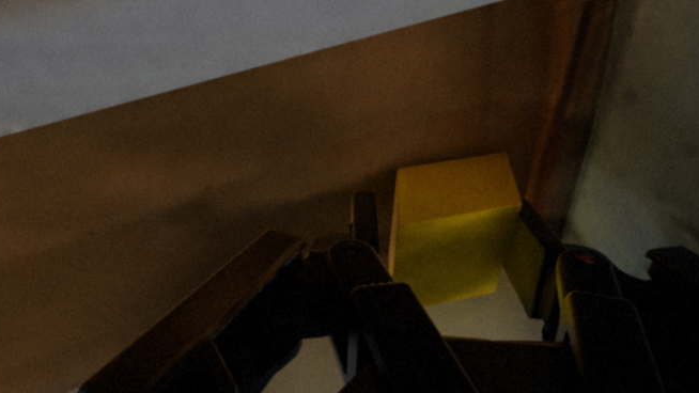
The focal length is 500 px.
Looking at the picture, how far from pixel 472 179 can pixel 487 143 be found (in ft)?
0.063

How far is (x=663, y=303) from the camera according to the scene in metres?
0.117

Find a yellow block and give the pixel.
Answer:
[481,192]

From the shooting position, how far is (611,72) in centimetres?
15.1

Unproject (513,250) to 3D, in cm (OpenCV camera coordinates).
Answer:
(5.0, 1.6, 15.5)

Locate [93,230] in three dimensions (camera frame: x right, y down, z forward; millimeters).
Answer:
(-75, 10, 143)

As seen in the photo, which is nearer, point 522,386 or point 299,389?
point 522,386

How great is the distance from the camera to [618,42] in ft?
0.474

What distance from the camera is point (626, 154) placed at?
0.508ft

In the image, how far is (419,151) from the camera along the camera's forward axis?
0.167 metres

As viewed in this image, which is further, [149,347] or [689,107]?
[689,107]

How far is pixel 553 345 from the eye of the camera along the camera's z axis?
0.097 m

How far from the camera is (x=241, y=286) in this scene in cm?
9.9

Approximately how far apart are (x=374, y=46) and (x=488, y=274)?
8.5cm

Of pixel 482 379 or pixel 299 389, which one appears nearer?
pixel 482 379

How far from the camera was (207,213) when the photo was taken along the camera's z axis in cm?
15.5

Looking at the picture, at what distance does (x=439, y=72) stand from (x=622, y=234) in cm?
8.3
